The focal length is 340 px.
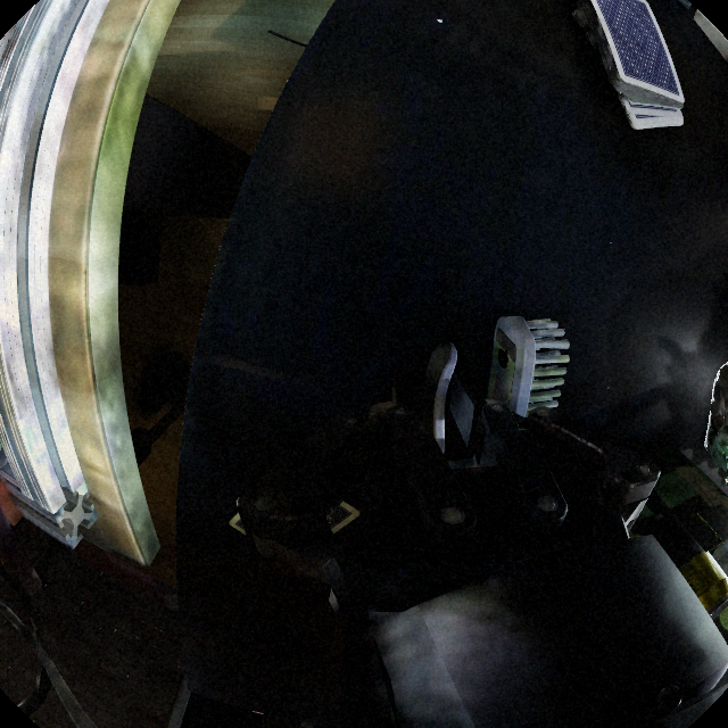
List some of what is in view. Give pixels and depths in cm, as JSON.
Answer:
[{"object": "scrub brush", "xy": [509, 331], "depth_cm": 14.7}]

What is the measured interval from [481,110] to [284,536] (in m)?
0.200

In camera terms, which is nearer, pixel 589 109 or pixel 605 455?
pixel 605 455

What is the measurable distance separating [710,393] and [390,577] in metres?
0.327

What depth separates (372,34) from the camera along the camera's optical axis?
4.59 inches

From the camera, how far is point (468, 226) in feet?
0.506

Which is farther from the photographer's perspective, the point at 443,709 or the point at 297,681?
the point at 297,681

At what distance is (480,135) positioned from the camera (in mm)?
137

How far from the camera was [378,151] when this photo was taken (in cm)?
14.2

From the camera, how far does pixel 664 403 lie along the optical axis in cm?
18.7

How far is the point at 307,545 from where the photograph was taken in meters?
0.076

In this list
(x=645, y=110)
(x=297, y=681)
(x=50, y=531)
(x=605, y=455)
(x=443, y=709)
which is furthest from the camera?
(x=297, y=681)

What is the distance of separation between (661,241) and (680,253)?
0.079 ft

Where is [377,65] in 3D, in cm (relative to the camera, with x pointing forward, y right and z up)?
(12.4, 0.7, 15.3)

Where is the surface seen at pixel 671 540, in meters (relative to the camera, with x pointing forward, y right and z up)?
(0.116, 0.178, -0.102)

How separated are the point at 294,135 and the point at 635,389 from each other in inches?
10.51

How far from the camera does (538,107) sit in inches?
5.01

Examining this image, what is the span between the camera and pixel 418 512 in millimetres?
80
